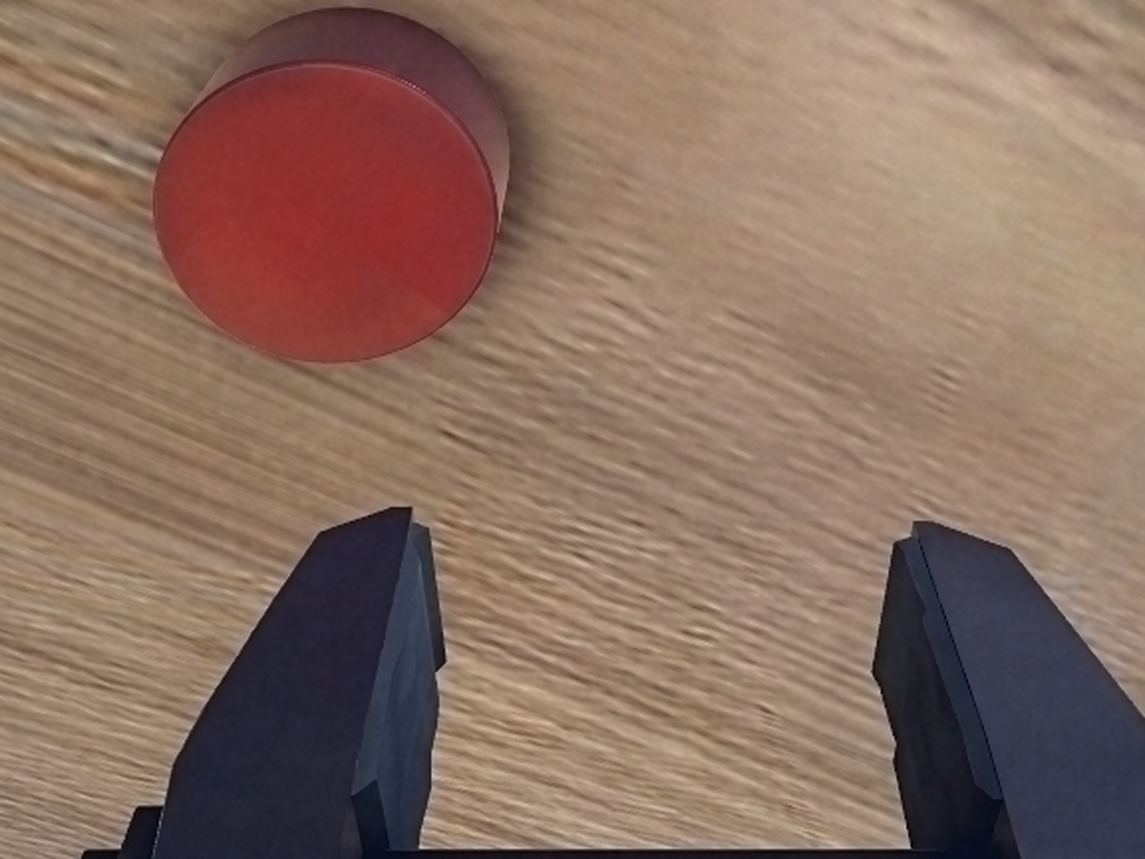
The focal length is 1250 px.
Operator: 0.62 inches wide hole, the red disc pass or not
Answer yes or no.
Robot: no
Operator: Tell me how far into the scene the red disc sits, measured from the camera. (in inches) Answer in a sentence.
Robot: It's about 5.5 inches away.
